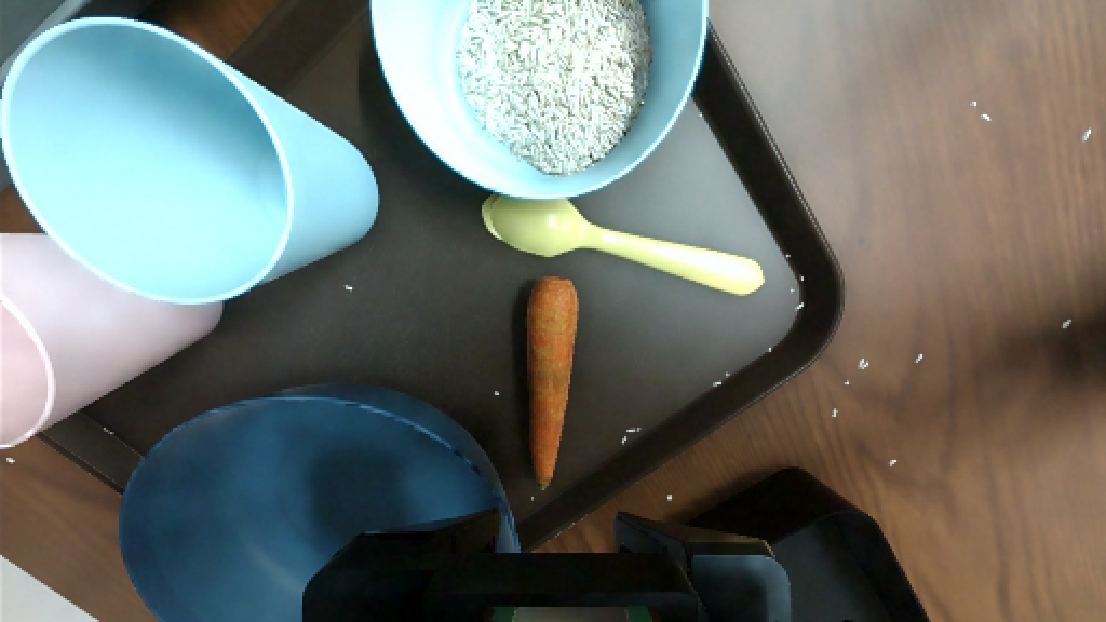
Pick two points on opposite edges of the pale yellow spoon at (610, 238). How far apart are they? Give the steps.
Physical size ≈ 15.7 cm
Opposite edges: (481, 213), (760, 268)
Size in the image = √((760 - 481)² + (268 - 213)²) = 284 px
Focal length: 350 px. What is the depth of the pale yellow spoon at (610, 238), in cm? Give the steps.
Depth = focal length × physical size / size in the image = 350 × 15.7 / 284 = 19.3 cm
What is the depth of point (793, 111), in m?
0.182
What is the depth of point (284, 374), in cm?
20.6
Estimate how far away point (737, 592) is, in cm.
7.0
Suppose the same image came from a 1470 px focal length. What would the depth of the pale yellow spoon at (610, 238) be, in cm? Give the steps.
Depth = focal length × physical size / size in the image = 1470 × 15.7 / 284 = 81.3 cm
